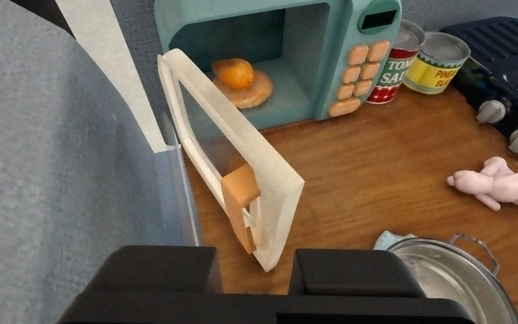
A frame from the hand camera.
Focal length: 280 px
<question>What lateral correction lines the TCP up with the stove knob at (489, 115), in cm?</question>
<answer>right 28.2 centimetres</answer>
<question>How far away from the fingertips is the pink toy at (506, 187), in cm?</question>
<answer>27.8 centimetres</answer>
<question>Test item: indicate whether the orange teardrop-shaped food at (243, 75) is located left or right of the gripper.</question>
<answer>left</answer>
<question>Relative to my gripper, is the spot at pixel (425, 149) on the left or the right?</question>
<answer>right</answer>
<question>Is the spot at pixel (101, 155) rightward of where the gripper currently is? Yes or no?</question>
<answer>no</answer>
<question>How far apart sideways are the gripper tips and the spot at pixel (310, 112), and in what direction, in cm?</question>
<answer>right 6.1 centimetres</answer>
